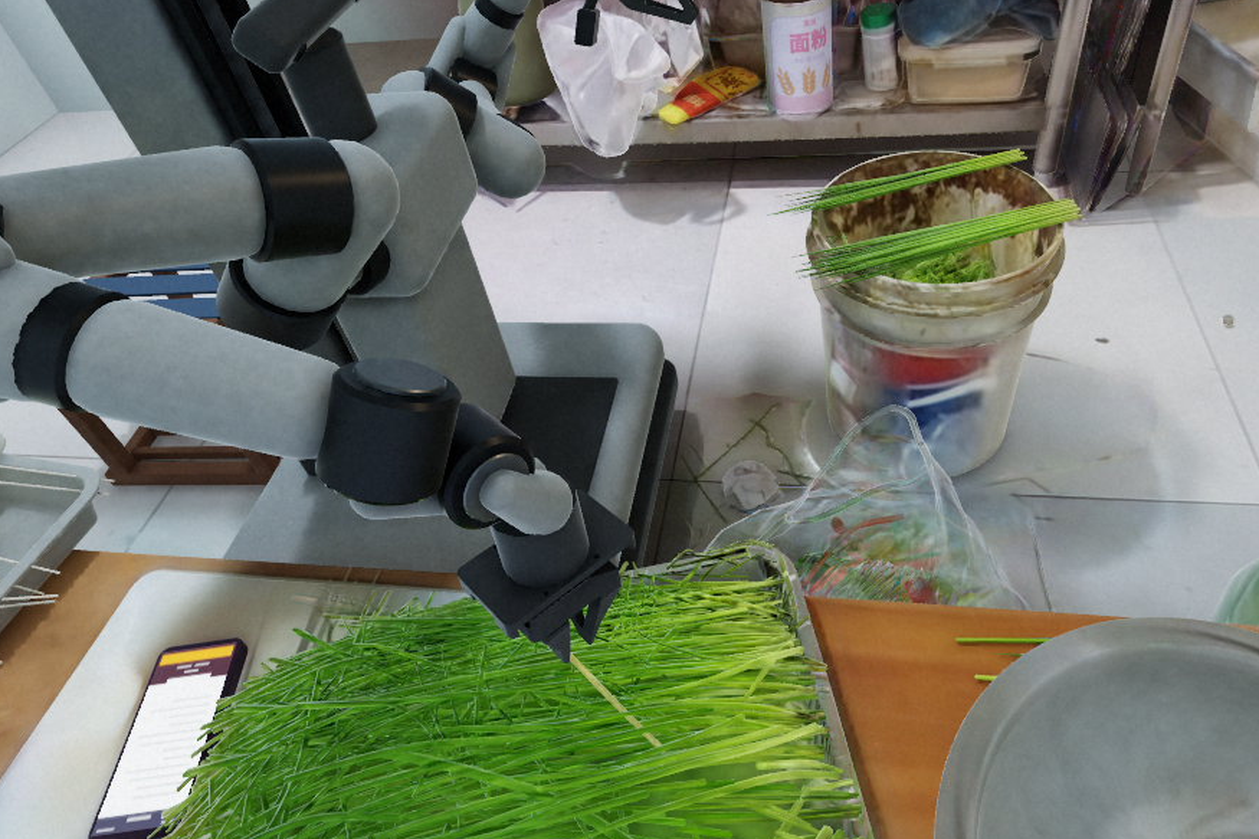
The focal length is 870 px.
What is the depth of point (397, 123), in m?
0.82
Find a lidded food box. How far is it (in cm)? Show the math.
Position in the image: (992, 79)
Edges: (908, 80), (1025, 78)
Size in the image = √((1025 − 908)² + (80 − 78)²) = 117 px
Physical size ≈ 20.8 cm
Depth = focal length × physical size ÷ size in the image = 870 × 20.8 ÷ 117 = 154.7 cm
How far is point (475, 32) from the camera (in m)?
1.17
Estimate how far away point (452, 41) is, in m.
1.18
